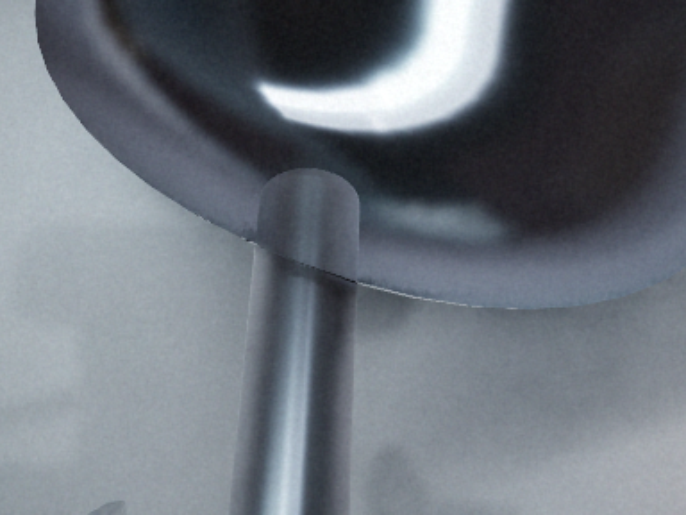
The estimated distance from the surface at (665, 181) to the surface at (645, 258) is 18 millimeters.
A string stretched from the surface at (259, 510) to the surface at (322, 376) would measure 21 millimeters.
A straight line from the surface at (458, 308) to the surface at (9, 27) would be 127 millimeters long.
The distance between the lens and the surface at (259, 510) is 115 millimeters.
